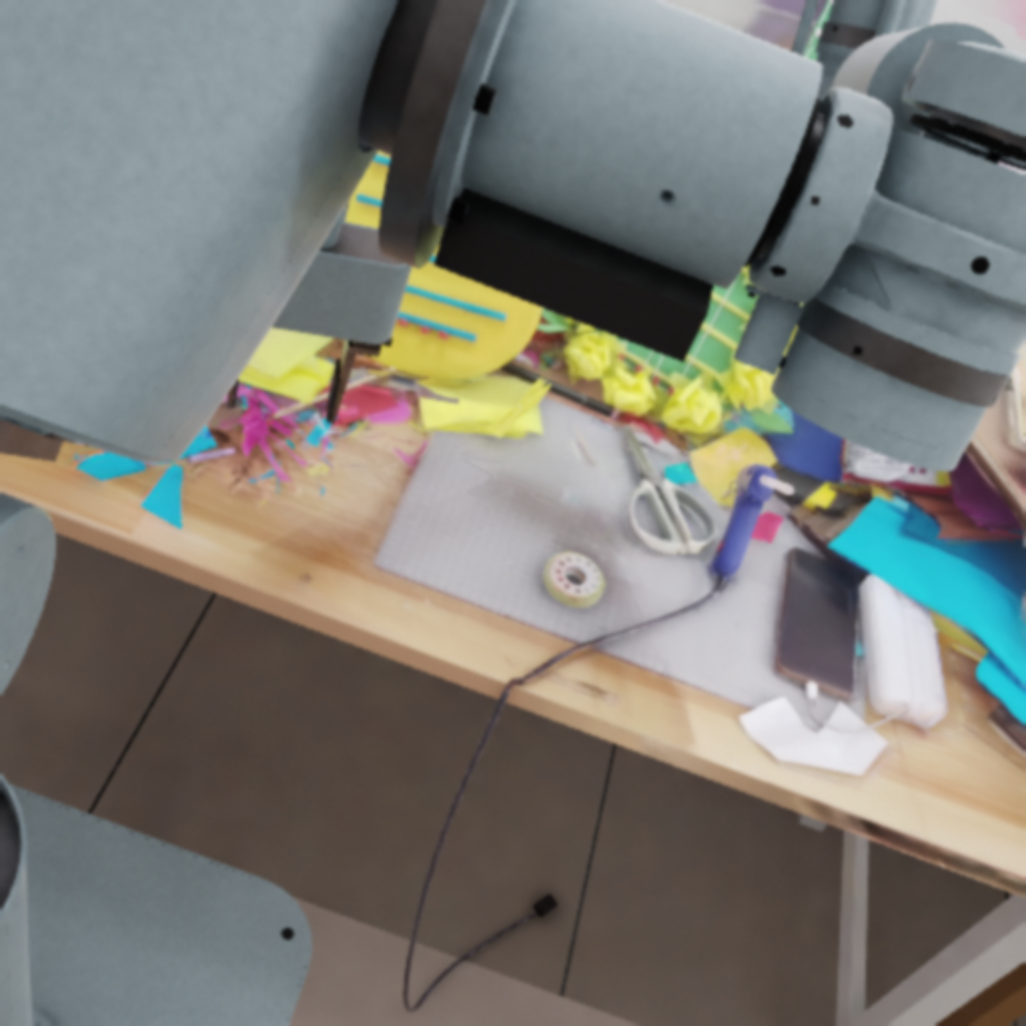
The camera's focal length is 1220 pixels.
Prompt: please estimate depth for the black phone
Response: 110.0 cm.

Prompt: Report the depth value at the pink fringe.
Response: 108.6 cm.

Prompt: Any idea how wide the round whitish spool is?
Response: 5.5 cm.

